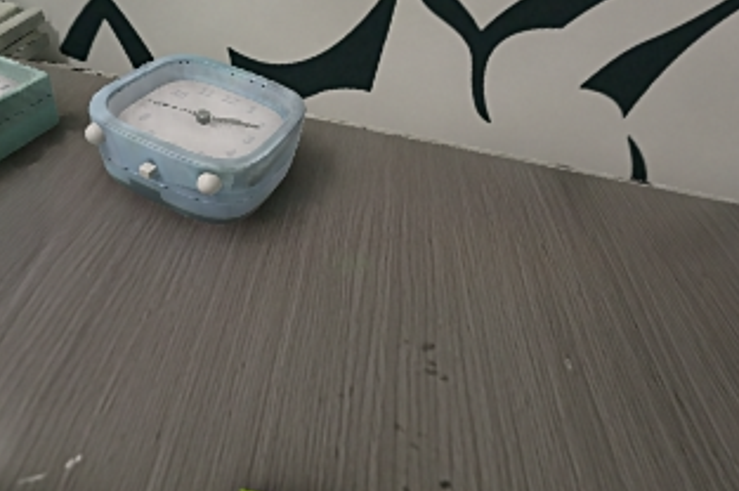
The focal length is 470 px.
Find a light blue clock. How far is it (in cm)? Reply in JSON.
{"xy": [197, 128], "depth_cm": 21.3}
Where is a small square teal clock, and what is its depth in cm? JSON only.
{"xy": [3, 100], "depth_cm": 22.2}
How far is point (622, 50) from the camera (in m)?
0.319
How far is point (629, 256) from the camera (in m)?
0.245
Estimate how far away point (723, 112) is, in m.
0.334
